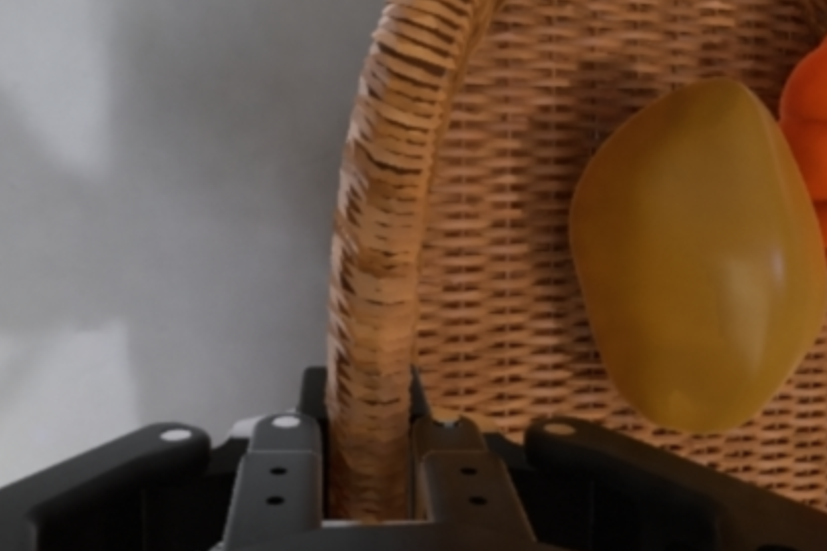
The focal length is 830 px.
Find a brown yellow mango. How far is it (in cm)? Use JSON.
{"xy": [677, 318], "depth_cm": 20.5}
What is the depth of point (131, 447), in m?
0.13
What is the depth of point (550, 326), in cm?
24.5
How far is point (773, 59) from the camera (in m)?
0.27
